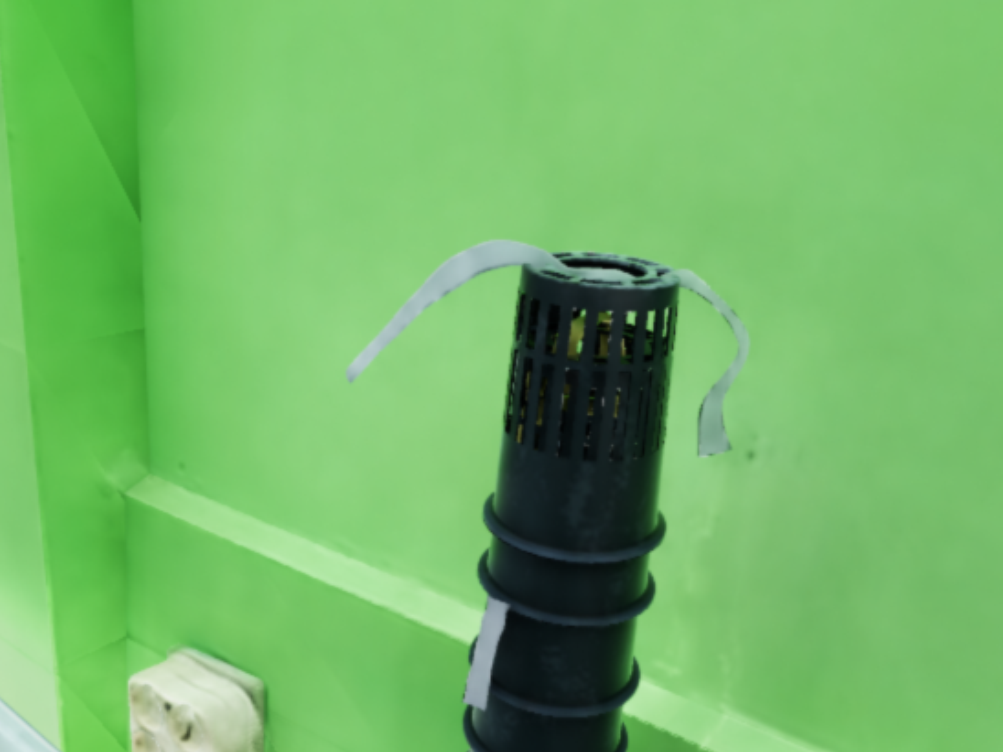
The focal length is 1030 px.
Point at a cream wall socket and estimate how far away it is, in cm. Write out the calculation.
Pixel: (215, 709)
Opposite edges: (129, 724), (263, 724)
Size in the image = 263 - 129 = 134 px
True size ~ 9.8 cm
Distance from the camera = focal length * true size / size in the image = 1030 * 9.8 / 134 = 75.3 cm
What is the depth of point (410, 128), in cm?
56.1
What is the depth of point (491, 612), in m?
0.438
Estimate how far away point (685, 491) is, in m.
0.539
